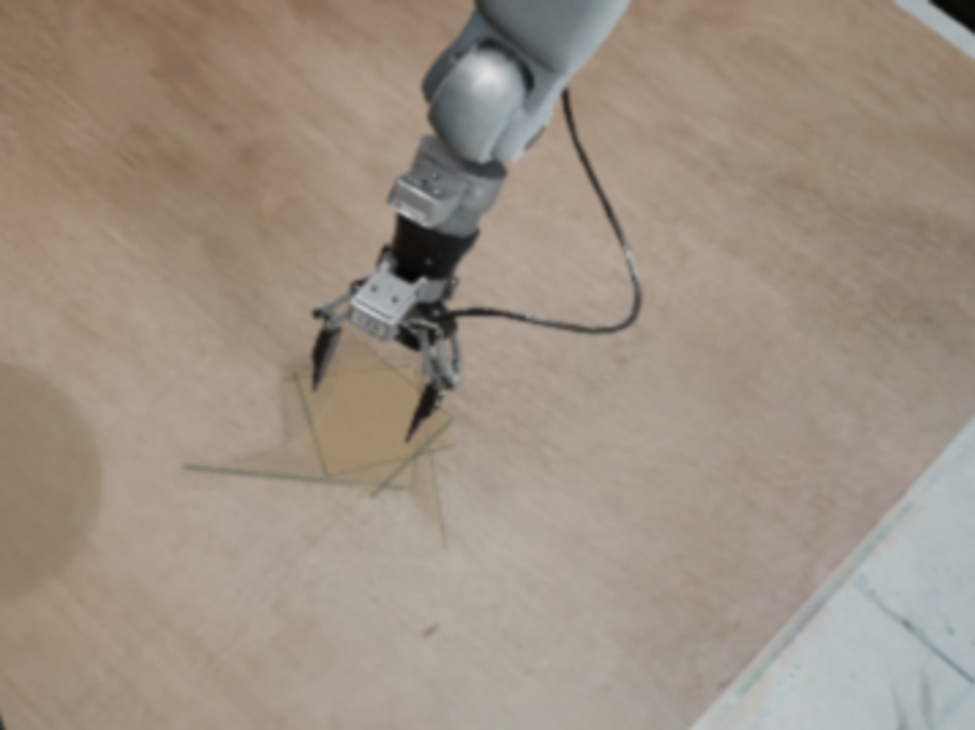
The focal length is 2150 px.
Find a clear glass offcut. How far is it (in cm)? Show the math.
Pixel: (374, 404)
Edge pixels: (332, 393), (411, 460)
Size in the image = √((411 − 332)² + (460 − 393)²) = 104 px
Actual size ≈ 9.2 cm
Depth = focal length × actual size / size in the image = 2150 × 9.2 / 104 = 190.2 cm
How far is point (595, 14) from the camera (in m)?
1.59
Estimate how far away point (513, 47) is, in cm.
164.6
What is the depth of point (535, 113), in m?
1.66
